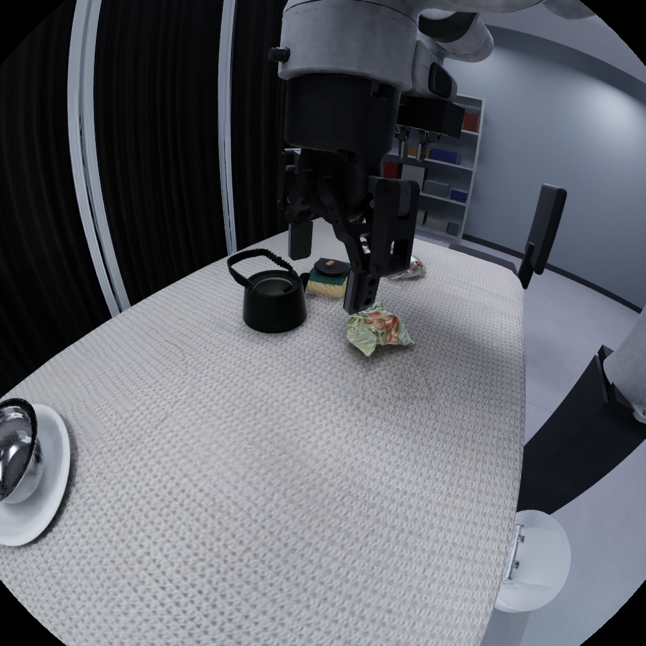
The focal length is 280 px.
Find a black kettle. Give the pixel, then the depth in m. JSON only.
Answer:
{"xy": [287, 307], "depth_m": 0.364}

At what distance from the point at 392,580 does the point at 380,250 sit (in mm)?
230

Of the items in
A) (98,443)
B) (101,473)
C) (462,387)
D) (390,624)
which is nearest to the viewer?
(390,624)

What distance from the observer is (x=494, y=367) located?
33.4cm

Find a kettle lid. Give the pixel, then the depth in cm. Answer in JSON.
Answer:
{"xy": [329, 265], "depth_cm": 46.4}

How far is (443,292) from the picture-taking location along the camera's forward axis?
19.84 inches

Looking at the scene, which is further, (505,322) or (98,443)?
(505,322)

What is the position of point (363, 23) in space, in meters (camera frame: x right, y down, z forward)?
(0.021, -0.154, 0.086)

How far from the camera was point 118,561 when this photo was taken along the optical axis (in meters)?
0.125

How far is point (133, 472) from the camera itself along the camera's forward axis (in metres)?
0.197

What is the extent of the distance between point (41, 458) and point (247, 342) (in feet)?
0.961

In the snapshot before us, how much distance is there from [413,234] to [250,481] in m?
0.227

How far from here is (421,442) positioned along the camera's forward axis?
9.85 inches

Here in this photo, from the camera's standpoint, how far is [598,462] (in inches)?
11.77

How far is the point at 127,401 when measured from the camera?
10.30 inches

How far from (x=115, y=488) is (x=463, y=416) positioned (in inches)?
14.11

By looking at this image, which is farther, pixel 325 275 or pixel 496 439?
pixel 325 275

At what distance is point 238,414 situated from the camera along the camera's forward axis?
26.8 centimetres

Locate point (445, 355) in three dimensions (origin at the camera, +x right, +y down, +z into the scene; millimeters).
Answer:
(164, 44, 357)
